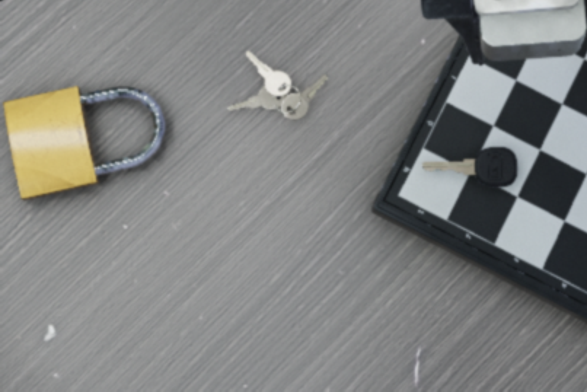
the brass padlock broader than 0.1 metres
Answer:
no
